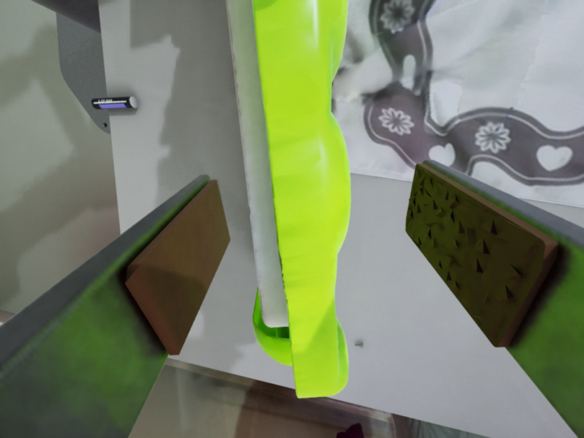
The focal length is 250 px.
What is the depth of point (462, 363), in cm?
25.6
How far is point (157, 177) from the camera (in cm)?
25.9
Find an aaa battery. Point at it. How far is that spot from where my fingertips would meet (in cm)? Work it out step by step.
Where the fingertips would meet: at (315, 204), depth ≈ 8.8 cm
Aaa battery: at (102, 104), depth ≈ 23.7 cm
Forward = object depth − fingertip depth = 23.7 − 8.8 = 14.9 cm
Right of the fingertips ≈ -19.0 cm
Down from the fingertips ≈ -10.5 cm
Total distance = √(forward² + right² + down²) = √(14.9² + (-19.0)² + (-10.5)²) = 26.3 cm
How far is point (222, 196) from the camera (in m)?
0.25
